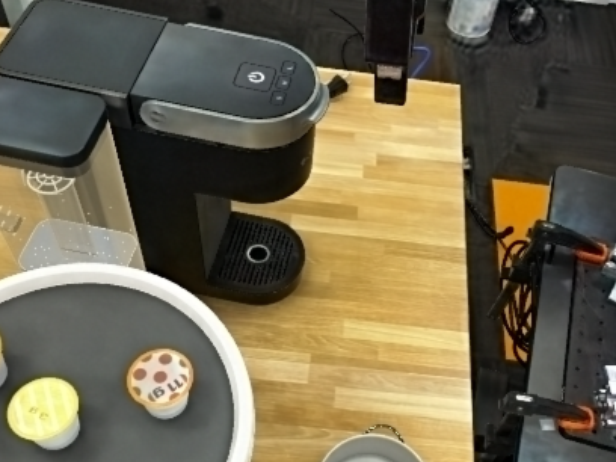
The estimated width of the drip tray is 0.110 m.
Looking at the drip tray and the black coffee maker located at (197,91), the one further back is the drip tray.
